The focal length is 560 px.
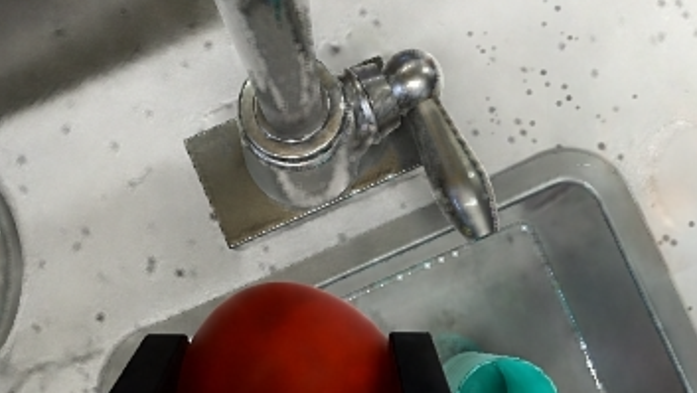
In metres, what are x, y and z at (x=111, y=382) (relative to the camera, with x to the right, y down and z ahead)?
(-0.104, 0.083, 0.237)

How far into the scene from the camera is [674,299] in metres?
0.246

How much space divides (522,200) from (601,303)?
76mm

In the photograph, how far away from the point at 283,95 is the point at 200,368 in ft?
0.274

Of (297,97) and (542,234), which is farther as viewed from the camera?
(542,234)

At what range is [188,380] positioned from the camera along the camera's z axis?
82mm

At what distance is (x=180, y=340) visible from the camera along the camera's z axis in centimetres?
8.8

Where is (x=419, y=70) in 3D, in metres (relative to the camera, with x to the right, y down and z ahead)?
(0.025, -0.043, 0.207)

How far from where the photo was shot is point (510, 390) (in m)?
0.295

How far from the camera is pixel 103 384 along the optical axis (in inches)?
9.36

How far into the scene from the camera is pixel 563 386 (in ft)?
0.994

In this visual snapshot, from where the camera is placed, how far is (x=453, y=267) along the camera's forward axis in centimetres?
31.4

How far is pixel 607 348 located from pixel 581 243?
0.060m

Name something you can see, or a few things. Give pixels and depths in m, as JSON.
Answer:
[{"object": "tap lever", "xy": [417, 97], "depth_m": 0.209}]

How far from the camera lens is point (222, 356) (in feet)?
0.258

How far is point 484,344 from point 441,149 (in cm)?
14.9
